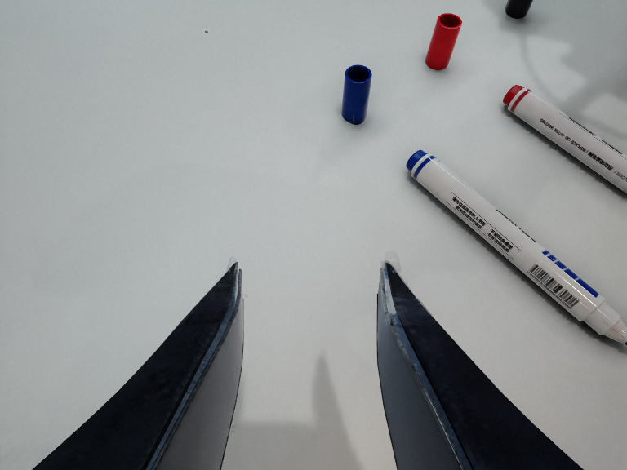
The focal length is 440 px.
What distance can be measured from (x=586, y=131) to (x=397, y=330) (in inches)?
8.78

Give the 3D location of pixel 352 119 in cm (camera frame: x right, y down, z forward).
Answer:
(2.3, -6.8, 26.1)

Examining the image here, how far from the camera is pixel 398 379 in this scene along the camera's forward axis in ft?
0.268

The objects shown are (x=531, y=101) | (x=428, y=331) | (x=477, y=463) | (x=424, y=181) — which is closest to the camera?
(x=477, y=463)

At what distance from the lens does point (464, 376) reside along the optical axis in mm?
71

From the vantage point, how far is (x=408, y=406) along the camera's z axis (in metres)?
0.077

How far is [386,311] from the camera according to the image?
0.088 metres

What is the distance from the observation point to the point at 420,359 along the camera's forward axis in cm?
7.5

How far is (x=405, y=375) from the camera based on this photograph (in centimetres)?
7.8

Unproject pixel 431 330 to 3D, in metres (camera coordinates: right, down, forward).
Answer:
(0.022, 0.018, 0.082)

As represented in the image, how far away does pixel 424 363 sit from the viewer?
0.074 meters

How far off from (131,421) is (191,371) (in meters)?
0.012

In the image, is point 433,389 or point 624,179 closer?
point 433,389

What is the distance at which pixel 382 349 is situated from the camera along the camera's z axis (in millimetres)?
93

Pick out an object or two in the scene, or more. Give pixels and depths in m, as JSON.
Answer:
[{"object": "marker", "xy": [488, 222], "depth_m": 0.217}]

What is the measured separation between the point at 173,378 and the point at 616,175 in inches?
9.98

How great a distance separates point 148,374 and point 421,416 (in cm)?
4.4

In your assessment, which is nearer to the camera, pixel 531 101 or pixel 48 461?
pixel 48 461
